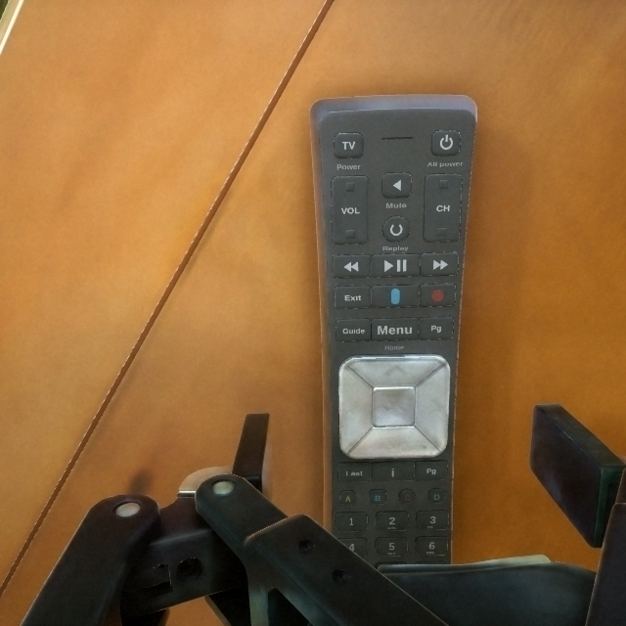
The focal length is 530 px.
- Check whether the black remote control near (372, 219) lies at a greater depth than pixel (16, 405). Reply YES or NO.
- NO
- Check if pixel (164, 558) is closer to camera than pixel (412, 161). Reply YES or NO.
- YES
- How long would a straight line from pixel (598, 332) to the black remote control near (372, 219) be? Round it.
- My estimate is 0.10 meters.
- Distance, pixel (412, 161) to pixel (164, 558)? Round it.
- About 0.11 meters apart.
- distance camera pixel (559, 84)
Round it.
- I'd say 0.17 meters.
